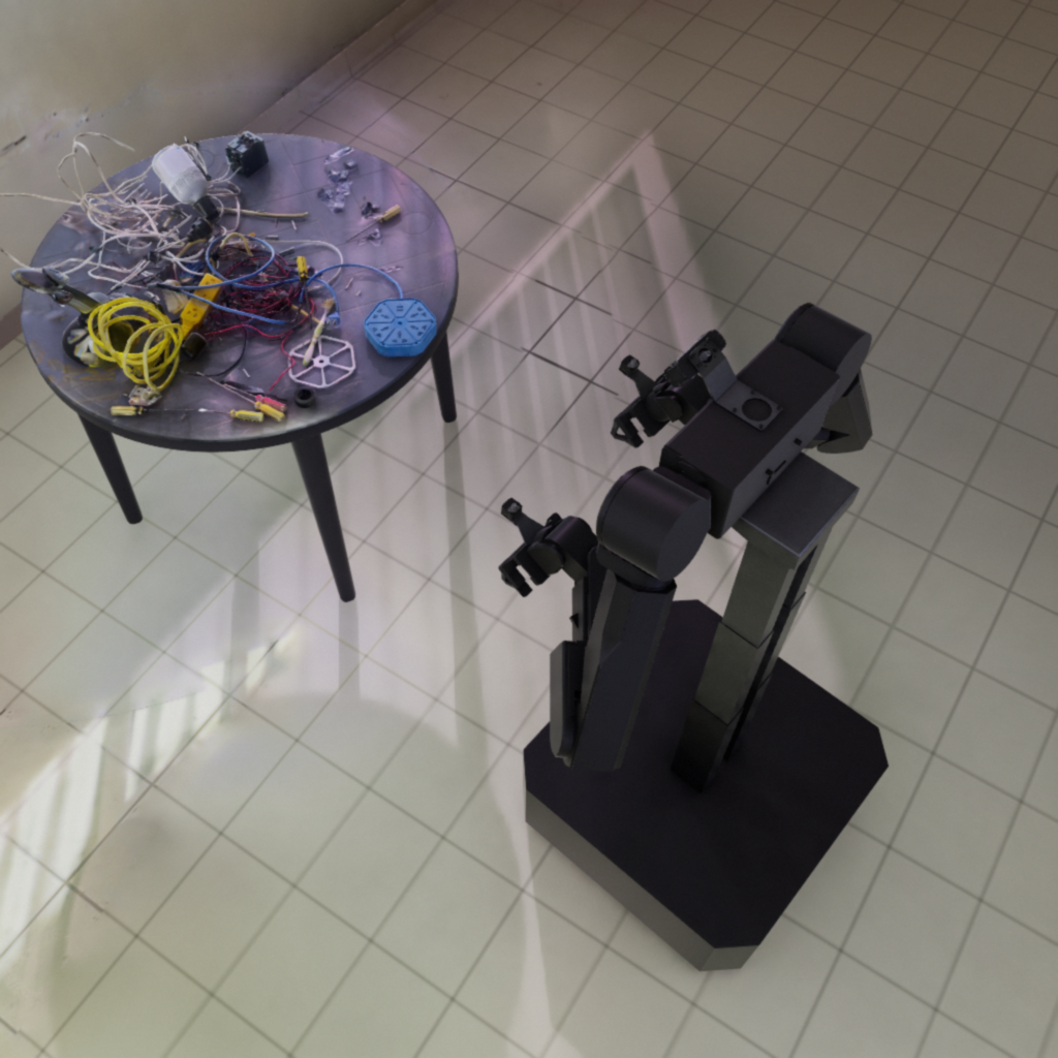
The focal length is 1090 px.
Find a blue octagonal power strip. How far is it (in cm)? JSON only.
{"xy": [390, 332], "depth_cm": 227.4}
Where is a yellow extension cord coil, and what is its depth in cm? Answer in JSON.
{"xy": [145, 365], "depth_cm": 211.1}
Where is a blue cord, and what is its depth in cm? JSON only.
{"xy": [273, 253], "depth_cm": 238.1}
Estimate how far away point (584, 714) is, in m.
1.53
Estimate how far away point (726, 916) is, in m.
2.12
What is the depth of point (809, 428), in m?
1.53
